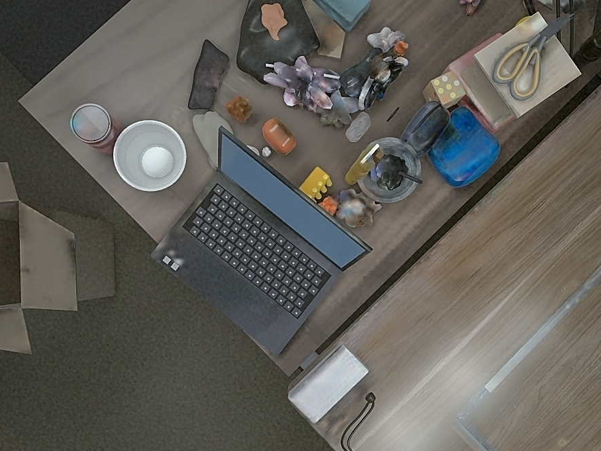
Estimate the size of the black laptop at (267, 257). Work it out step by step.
Physical span ≈ 32.6 cm
Opposite edges: (195, 198), (320, 300)
Span in the image = √((320 − 195)² + (300 − 198)²) = 161 px
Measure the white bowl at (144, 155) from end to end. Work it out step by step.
Physical span ≈ 13.7 cm
Opposite edges: (124, 130), (175, 181)
Span in the image = √((175 − 124)² + (181 − 130)²) = 72 px
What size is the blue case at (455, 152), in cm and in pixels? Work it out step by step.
Physical span ≈ 13.2 cm
Opposite edges: (436, 171), (484, 126)
Span in the image = √((484 − 436)² + (171 − 126)²) = 66 px
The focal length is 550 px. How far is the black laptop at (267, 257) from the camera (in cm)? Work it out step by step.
Distance from the camera = focal length × physical span / span in the image = 550 × 32.6 / 161 = 111.4 cm
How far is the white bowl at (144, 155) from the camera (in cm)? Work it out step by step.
Distance from the camera = focal length × physical span / span in the image = 550 × 13.7 / 72 = 104.7 cm
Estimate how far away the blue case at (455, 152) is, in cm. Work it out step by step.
Distance from the camera = focal length × physical span / span in the image = 550 × 13.2 / 66 = 110.0 cm
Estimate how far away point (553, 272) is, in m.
1.09
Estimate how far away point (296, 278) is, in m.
1.12
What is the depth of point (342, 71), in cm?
115.1
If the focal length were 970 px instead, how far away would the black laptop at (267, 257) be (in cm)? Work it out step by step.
Distance from the camera = focal length × physical span / span in the image = 970 × 32.6 / 161 = 196.4 cm
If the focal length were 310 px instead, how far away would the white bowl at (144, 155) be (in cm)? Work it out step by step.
Distance from the camera = focal length × physical span / span in the image = 310 × 13.7 / 72 = 59.0 cm
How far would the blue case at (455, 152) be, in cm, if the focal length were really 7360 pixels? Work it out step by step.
Distance from the camera = focal length × physical span / span in the image = 7360 × 13.2 / 66 = 1472.0 cm
